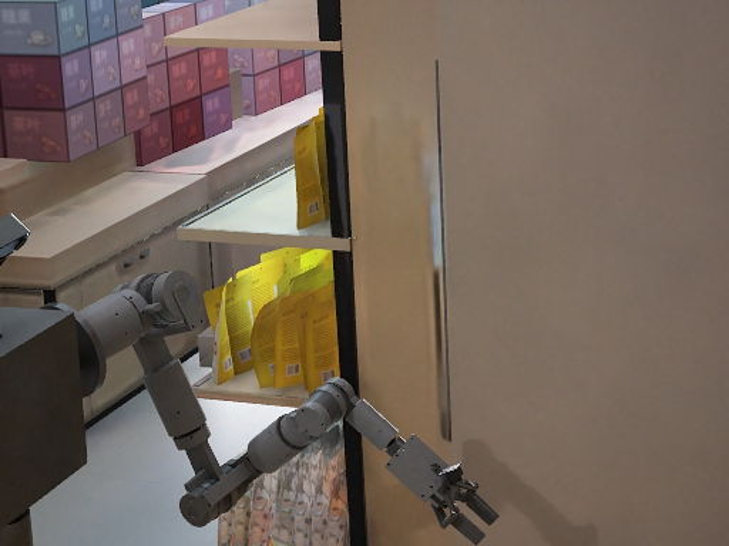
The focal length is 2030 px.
Of the two, point (493,347) and point (57,438), which is closest to the camera? Use a full sentence.
Depth-wise, of point (493,347) and point (57,438), the nearer is point (57,438).

Of the two, point (29,350) and point (518,122), which is closest to the camera? Use a full sentence.
Depth-wise, of point (29,350) and point (518,122), the nearer is point (29,350).

How far into the scene is the yellow snack packet at (311,178), counting from the camera? Use a full sentence.
By my estimate, the yellow snack packet at (311,178) is 3.87 m from the camera.

How far apart, point to point, are the yellow snack packet at (311,178) and point (29,350)? Use a full sentence.
The straight-line distance between the yellow snack packet at (311,178) and point (29,350) is 0.91 m.

Please report the distance between the lens and point (567,87). Use a full sentence.
In this image, the depth of point (567,87) is roughly 3.55 m.

